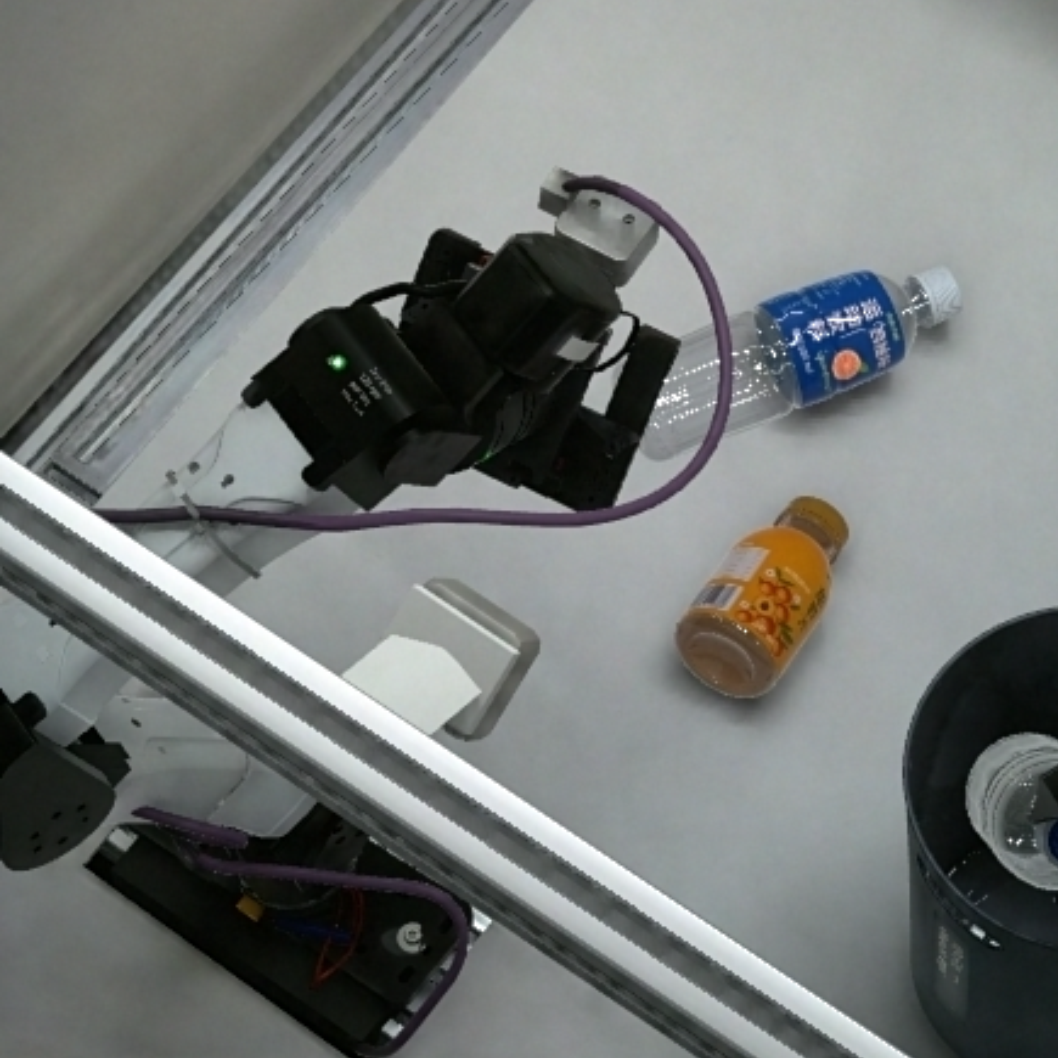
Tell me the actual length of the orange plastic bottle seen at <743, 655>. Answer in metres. 0.12 meters
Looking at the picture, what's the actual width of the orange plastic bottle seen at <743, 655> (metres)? 0.06 meters
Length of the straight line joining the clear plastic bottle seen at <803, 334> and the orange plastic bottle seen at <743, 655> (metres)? 0.20 meters
